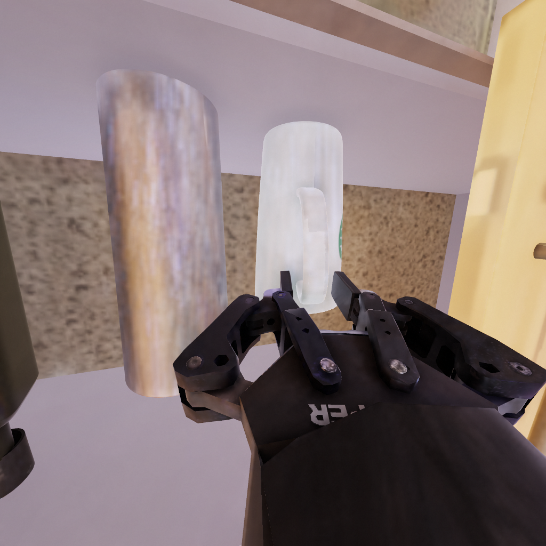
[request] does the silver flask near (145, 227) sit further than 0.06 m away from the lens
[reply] yes
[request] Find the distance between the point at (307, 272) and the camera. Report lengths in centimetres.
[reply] ~12.8 cm
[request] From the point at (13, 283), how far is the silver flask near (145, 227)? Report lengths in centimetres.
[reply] ~12.2 cm
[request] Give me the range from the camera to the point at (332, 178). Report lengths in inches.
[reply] ~6.6 in
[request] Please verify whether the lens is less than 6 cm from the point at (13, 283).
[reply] no
